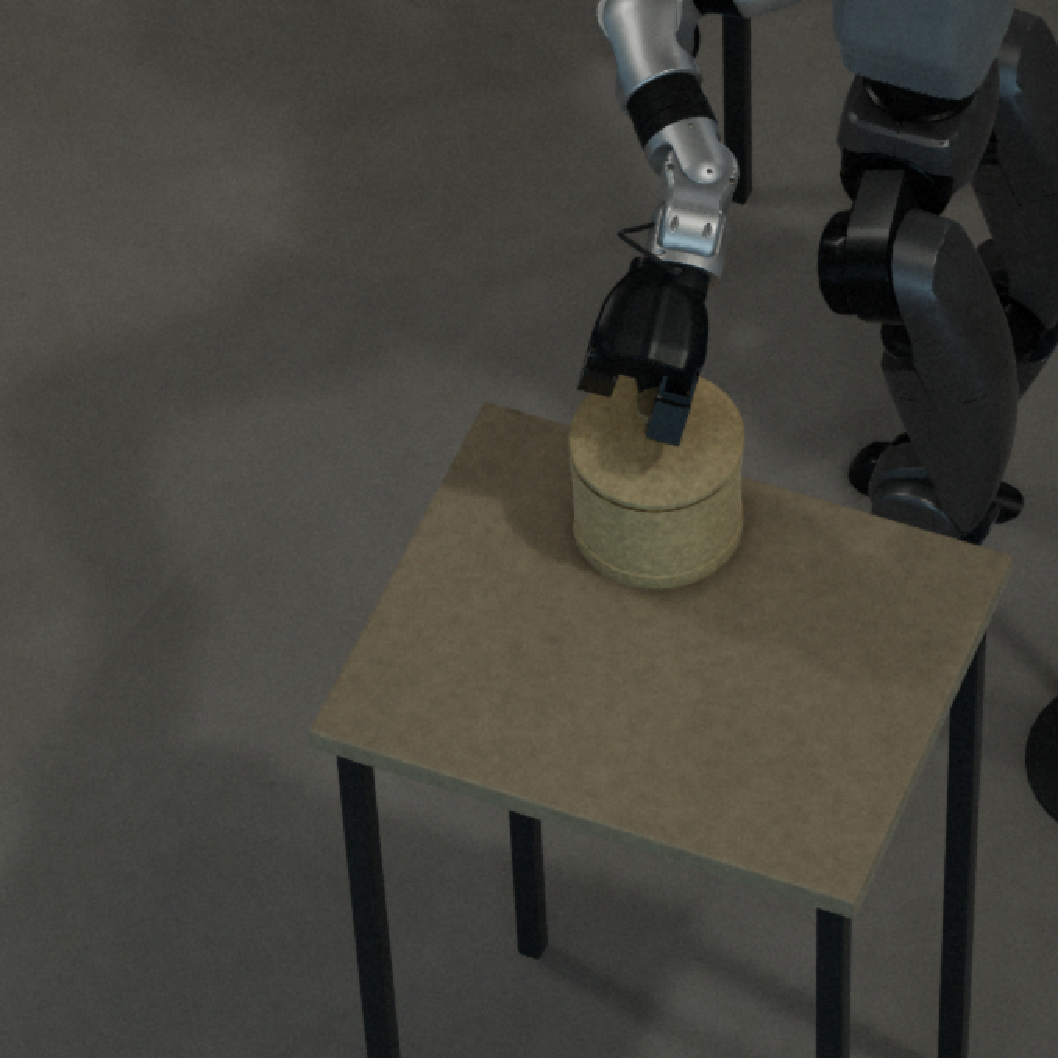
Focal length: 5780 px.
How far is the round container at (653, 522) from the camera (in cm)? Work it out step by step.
True span: about 13.0 cm
Edges: (572, 522), (742, 523)
Span in pixels = sqrt((742 - 572)^2 + (523 - 522)^2) = 170 px
Depth = focal length * true span / span in pixels = 5780 * 13.0 / 170 = 442.0 cm
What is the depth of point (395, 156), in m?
5.72
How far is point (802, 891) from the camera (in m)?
4.26
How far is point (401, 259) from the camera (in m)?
5.63
